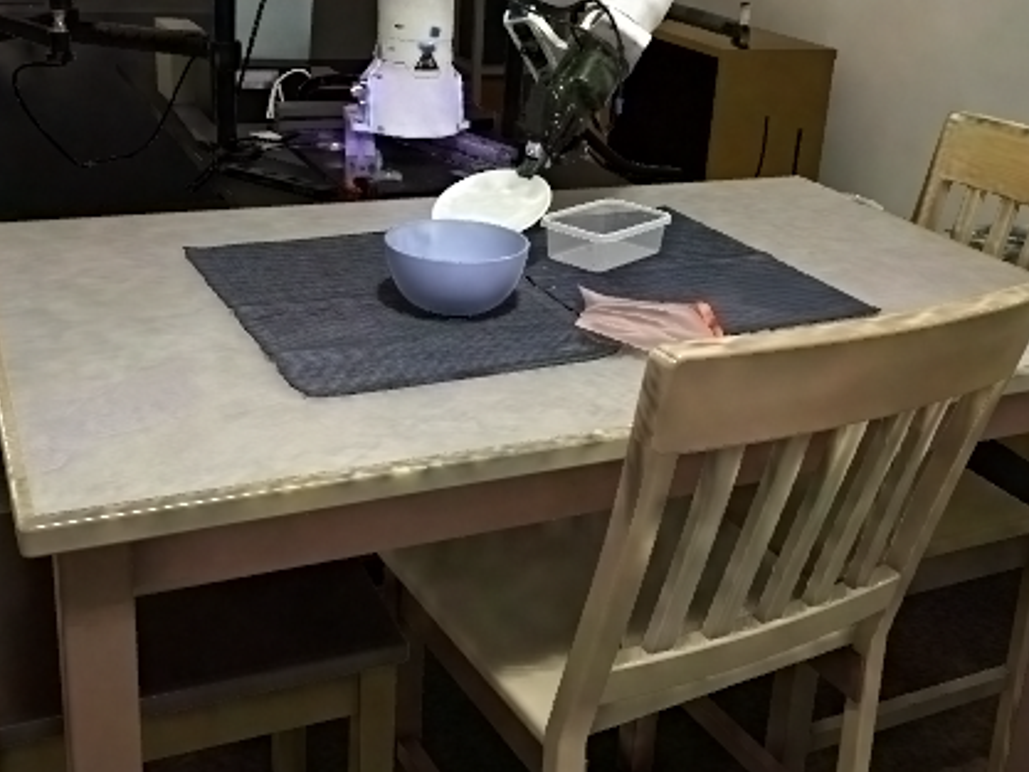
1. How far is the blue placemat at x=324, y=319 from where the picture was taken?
About 4.2 ft.
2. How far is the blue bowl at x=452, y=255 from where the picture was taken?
About 4.6 ft.
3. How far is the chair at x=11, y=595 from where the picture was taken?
About 4.4 ft.
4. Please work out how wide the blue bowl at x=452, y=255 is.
About 0.4 ft.
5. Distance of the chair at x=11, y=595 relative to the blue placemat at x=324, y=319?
About 1.4 ft.
